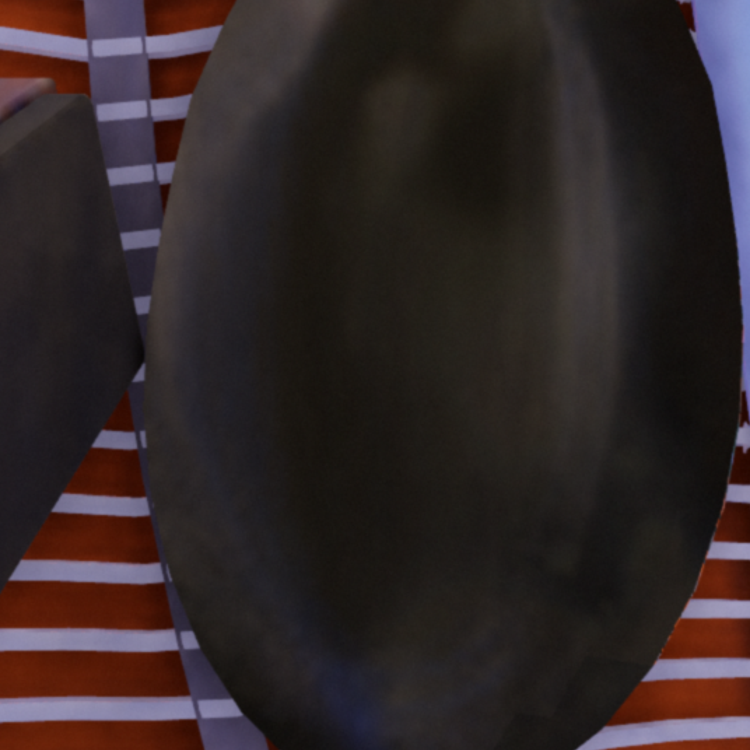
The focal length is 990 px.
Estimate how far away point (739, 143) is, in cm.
10.3
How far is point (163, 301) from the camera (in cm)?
8.2
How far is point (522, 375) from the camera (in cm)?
8.8
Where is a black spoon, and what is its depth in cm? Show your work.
Position in the image: (538, 377)
Edges: (152, 282), (740, 282)
Apparent span = 740 - 152 = 588 px
Real span ≈ 4.8 cm
Distance from the camera = focal length × real span / apparent span = 990 × 4.8 / 588 = 8.1 cm
